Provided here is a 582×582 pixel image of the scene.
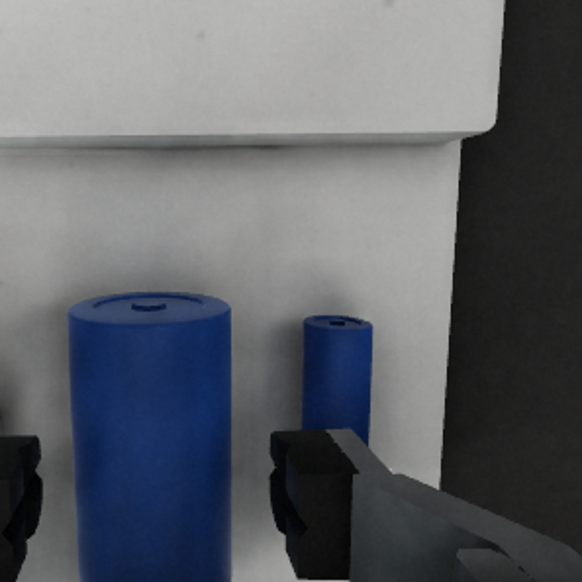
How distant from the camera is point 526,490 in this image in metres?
0.15

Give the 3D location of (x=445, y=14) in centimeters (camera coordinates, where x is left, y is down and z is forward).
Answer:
(-2.6, -5.5, 9.6)

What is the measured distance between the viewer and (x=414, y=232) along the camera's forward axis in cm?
11.7

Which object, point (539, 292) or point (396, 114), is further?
point (539, 292)

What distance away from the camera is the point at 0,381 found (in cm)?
9.1

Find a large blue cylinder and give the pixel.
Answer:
(167,541)

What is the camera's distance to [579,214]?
0.14m

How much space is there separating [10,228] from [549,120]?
13.3cm

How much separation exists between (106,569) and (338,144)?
0.325 ft

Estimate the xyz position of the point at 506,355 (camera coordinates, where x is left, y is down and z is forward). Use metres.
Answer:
(-0.048, 0.016, 0.137)

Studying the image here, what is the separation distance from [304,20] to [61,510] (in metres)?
0.13

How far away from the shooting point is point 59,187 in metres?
0.09

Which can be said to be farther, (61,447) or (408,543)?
(61,447)

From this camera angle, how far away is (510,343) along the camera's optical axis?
0.450 feet

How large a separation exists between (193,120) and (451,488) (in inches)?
4.64

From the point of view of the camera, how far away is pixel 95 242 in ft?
0.31

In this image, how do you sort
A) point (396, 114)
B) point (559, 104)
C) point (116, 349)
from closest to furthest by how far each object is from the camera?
point (116, 349) < point (396, 114) < point (559, 104)

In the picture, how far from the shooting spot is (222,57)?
0.08 metres
